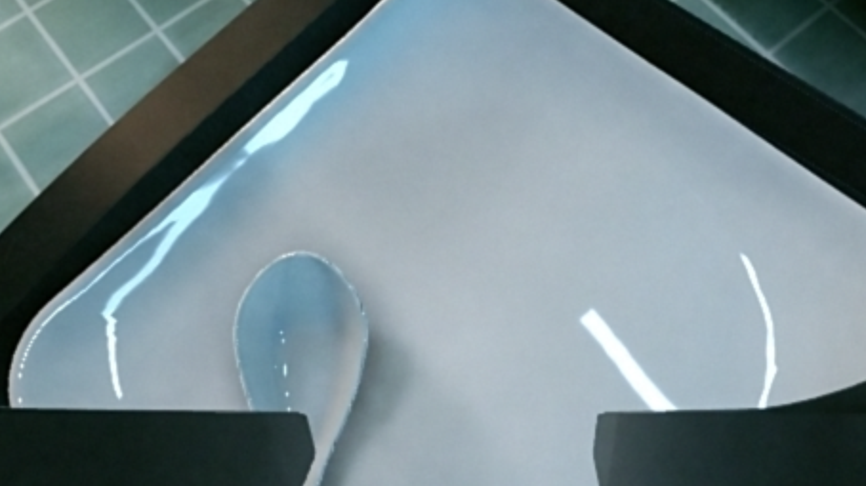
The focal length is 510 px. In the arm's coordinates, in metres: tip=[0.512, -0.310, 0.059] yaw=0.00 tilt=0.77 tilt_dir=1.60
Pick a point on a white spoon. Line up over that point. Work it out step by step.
White spoon: pixel (300, 355)
Going straight down, the gripper lands at: (476, 432)
Offset right in the picture ≈ -0.060 m
Offset up in the picture ≈ 0.026 m
Picture right, in the arm's axes = (cos(yaw), sin(yaw)) = (cos(0.00), sin(0.00)) = (1.000, 0.000)
Picture up, in the arm's axes = (-sin(yaw), cos(yaw)) = (0.000, 1.000)
Move = offset right × picture right + offset up × picture up = -0.060 × (1.000, 0.000) + 0.026 × (0.000, 1.000) = (-0.060, 0.026) m
New position = tip + move = (0.512, -0.310) + (-0.060, 0.026) = (0.452, -0.284) m
Length of the move = √((-0.060)² + 0.026²) = 0.065 m
Lined up already (within 0.02 m)? 0.065 ≥ 0.02, so no
